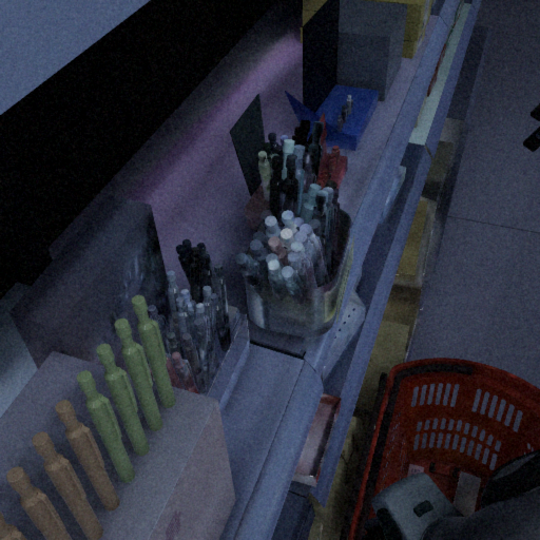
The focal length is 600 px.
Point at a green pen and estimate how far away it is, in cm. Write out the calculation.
Position in the image: (121, 460)
Endpoints: (97, 430), (116, 421)
Apparent size = √((116 − 97)² + (430 − 421)²) = 21 px
Physical size ≈ 1.1 cm
Depth = focal length × physical size ÷ apparent size = 600 × 1.1 ÷ 21 = 31.4 cm
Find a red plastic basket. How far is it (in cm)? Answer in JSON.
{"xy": [473, 377], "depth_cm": 121.4}
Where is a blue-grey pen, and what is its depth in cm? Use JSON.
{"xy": [172, 284], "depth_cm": 50.0}
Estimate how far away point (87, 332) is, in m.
0.448
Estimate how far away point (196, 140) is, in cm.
89.2
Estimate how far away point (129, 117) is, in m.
0.839
